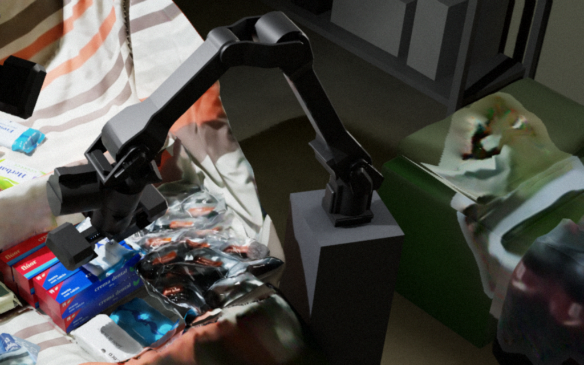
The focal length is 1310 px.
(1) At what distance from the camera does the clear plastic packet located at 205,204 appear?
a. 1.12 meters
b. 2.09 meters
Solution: b. 2.09 meters
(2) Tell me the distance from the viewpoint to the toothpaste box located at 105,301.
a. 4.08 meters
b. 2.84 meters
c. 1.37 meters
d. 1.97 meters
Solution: d. 1.97 meters
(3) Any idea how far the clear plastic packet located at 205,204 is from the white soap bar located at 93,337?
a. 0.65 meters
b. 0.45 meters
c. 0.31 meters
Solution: c. 0.31 meters
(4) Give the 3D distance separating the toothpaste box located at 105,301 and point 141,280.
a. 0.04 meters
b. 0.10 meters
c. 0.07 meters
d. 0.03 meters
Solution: c. 0.07 meters
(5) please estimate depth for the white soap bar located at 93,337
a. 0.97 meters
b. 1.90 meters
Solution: b. 1.90 meters
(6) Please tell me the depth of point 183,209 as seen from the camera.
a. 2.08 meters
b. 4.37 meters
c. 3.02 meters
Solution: a. 2.08 meters
